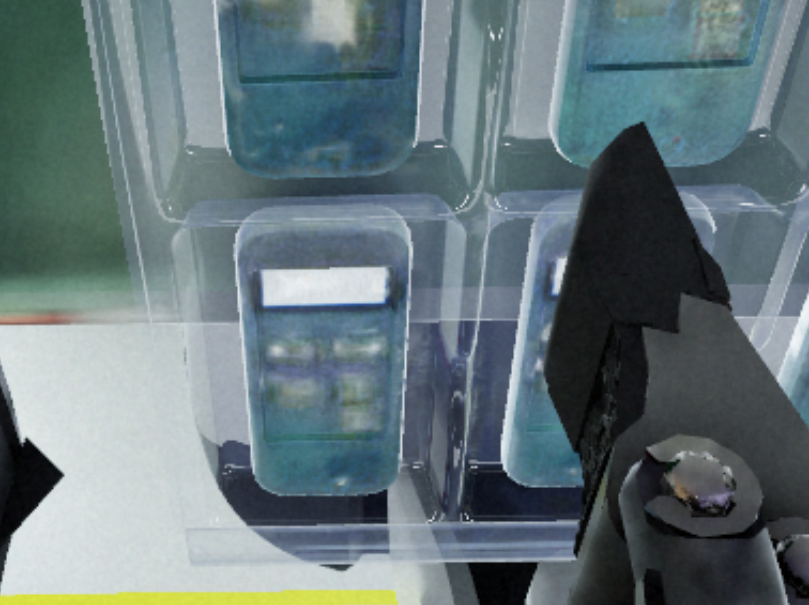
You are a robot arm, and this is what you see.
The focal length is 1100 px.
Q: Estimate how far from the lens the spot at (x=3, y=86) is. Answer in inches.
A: 12
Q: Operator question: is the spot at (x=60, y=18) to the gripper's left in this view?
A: yes
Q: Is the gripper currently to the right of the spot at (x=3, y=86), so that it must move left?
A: yes
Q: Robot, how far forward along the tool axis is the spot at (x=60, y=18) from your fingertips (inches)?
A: 6
